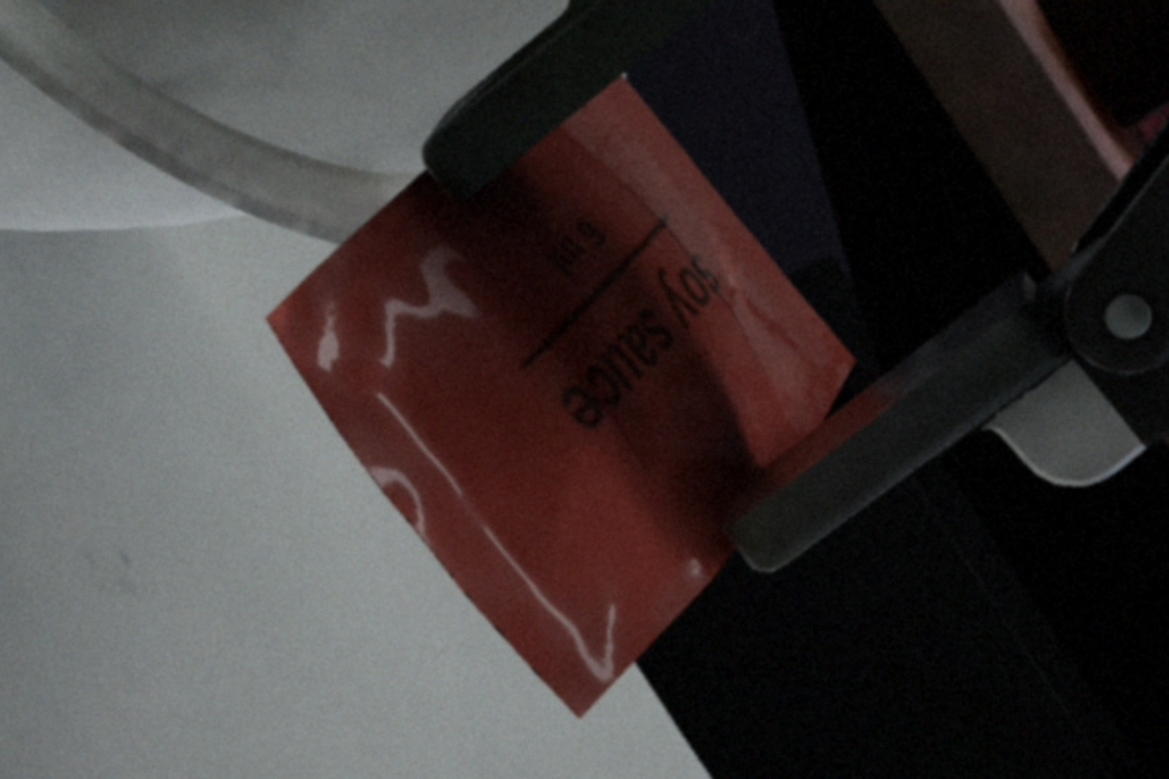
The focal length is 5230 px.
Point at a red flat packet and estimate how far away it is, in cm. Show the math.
Location: (548, 422)
Endpoints: (415, 178), (727, 559)
Span in pixels = sqrt((727 - 415)^2 + (559 - 178)^2) = 492 px
Physical span ≈ 4.9 cm
Depth = focal length * physical span / span in pixels = 5230 * 4.9 / 492 = 52.1 cm
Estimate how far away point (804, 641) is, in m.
2.03
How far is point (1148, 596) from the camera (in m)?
1.22
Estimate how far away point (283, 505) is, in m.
0.64
